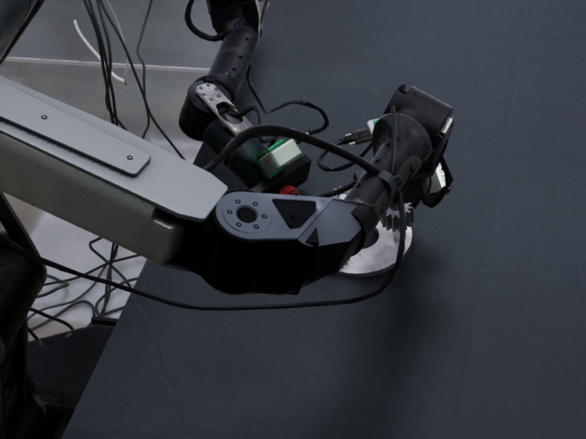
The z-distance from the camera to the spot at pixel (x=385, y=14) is 5.8 feet.
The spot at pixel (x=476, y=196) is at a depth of 4.7 feet.
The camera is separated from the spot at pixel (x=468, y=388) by 3.9 feet.
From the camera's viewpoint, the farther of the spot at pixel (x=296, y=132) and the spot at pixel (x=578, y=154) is the spot at pixel (x=578, y=154).
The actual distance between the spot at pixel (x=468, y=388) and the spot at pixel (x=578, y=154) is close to 1.4 feet.
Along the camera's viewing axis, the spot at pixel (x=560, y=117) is 5.0 feet out.
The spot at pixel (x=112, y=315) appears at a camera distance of 8.4 feet.
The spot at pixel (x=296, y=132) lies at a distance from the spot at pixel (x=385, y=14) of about 2.8 feet.
